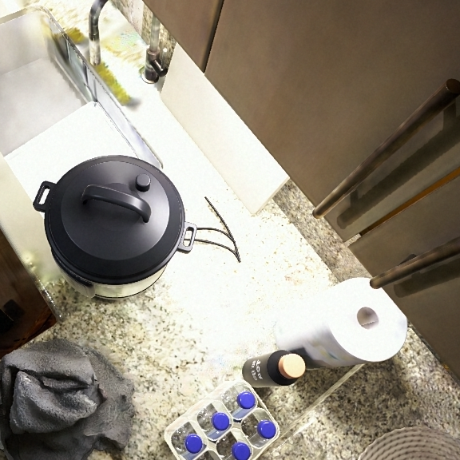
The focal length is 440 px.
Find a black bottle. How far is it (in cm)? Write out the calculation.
Pixel: (263, 364)
Opposite edges: (264, 353), (272, 386)
Apparent span = sqrt((272 - 264)**2 + (386 - 353)**2) = 34 px
Physical span ~ 6.4 cm
Distance from the camera = focal length * physical span / apparent span = 440 * 6.4 / 34 = 82.8 cm
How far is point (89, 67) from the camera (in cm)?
126.4
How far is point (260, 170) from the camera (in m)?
1.032
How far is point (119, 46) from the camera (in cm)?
128.8
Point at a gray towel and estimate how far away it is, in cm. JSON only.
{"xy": [37, 390], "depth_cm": 83.8}
